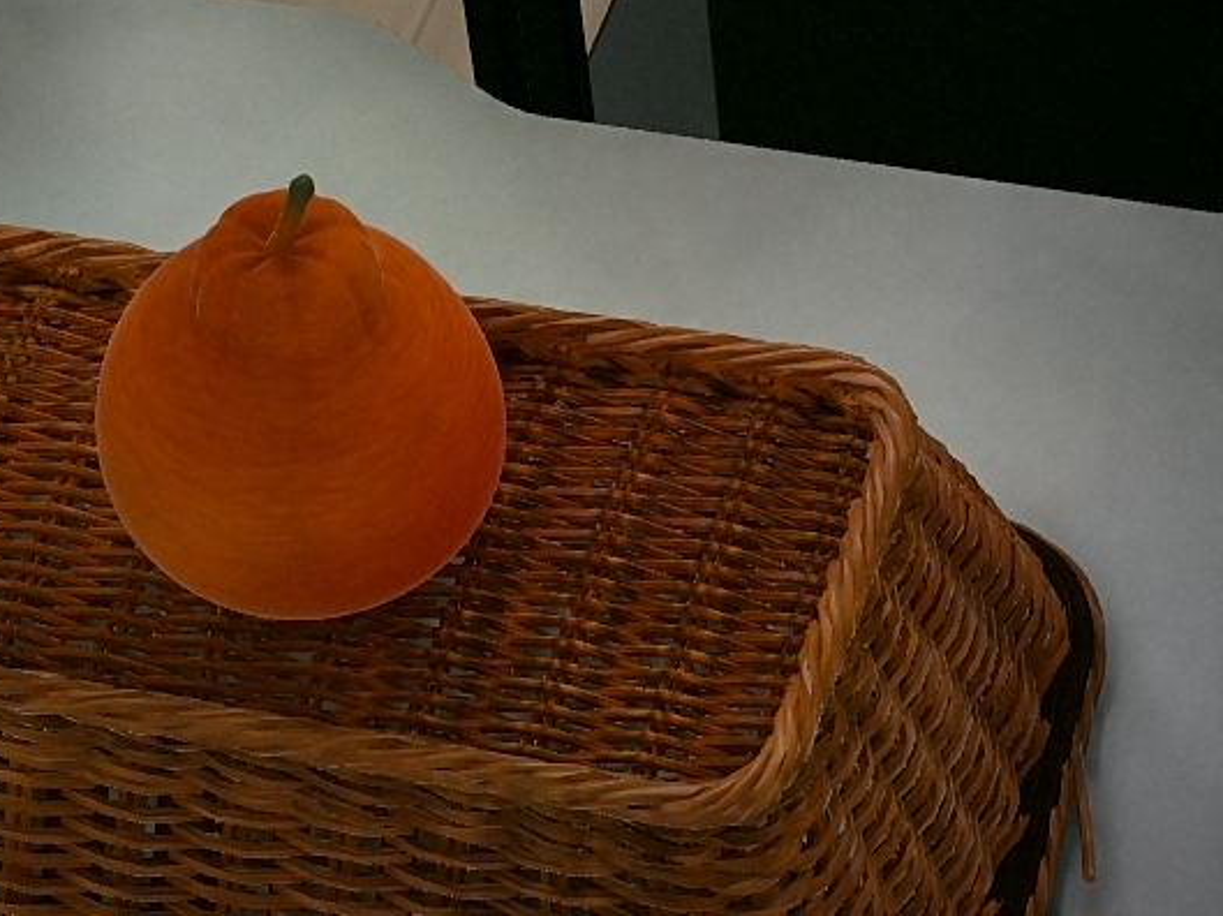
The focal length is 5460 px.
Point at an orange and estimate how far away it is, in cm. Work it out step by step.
Position in the image: (262, 454)
Endpoints: (152, 273), (443, 564)
Size in pixels = sqrt((443 - 152)^2 + (564 - 273)^2) = 412 px
Physical size ≈ 8.4 cm
Depth = focal length * physical size / size in pixels = 5460 * 8.4 / 412 = 111.3 cm
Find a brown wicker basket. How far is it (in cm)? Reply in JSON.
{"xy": [898, 595], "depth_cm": 115.1}
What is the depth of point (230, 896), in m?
1.14
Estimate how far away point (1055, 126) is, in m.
1.81
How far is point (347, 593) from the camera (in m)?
1.11
